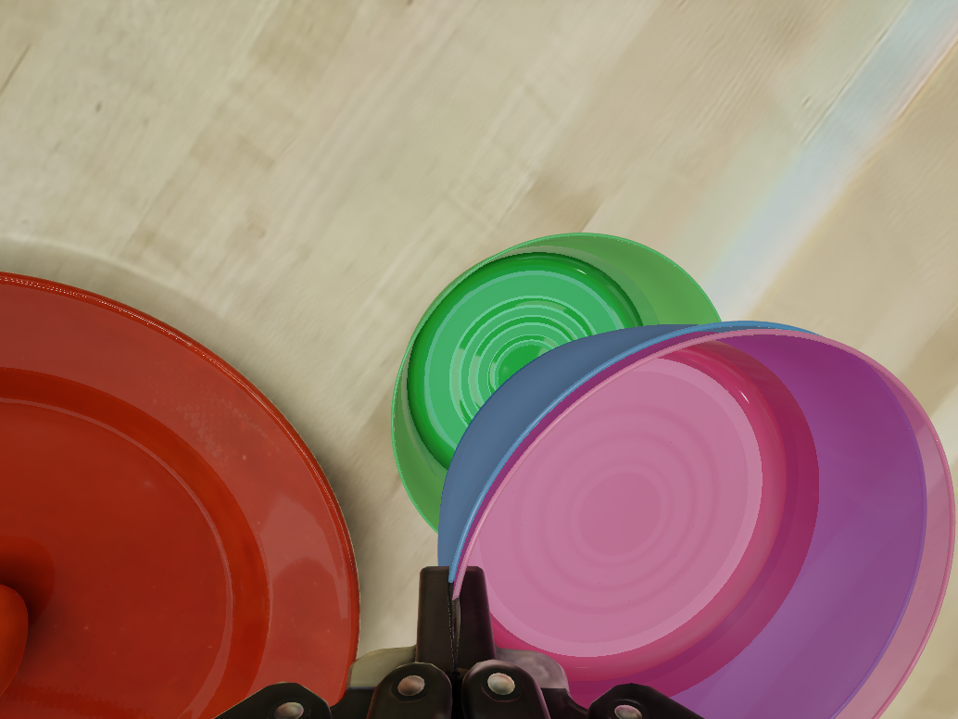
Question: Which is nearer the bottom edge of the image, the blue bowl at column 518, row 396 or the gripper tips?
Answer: the gripper tips

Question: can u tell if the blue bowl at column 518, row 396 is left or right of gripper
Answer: right

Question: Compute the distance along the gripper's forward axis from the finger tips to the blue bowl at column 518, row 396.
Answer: 18 mm

